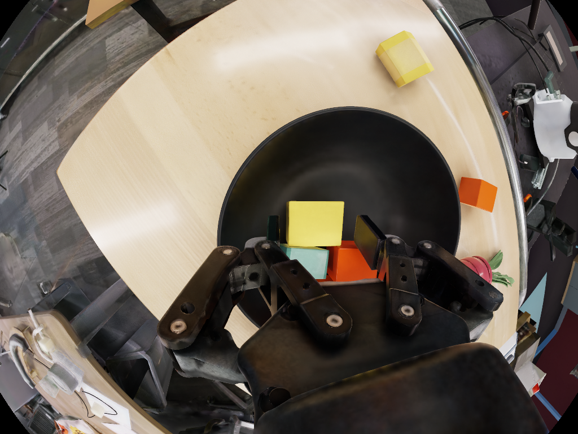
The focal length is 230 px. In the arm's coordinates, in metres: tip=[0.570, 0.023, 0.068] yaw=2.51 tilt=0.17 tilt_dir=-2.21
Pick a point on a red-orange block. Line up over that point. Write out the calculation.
Red-orange block: at (477, 198)
Going straight down, the gripper lands at: (309, 216)
Offset right in the image ≈ 0.163 m
Offset up in the image ≈ 0.025 m
Image right, in the arm's axes = (cos(yaw), sin(yaw)) = (cos(2.51), sin(2.51)) = (-0.807, 0.590)
Image up, in the arm's axes = (-sin(yaw), cos(yaw)) = (-0.590, -0.807)
Move = offset right * image right + offset up * image up = 0.163 * (-0.807, 0.590) + 0.025 * (-0.590, -0.807) = (-0.146, 0.076) m
New position = tip + move = (0.570, 0.023) + (-0.146, 0.076) = (0.424, 0.099) m
Length of the move = sqrt((-0.146)^2 + 0.076^2) = 0.165 m
Already lined up (within 0.02 m)? 0.165 >= 0.02, so no
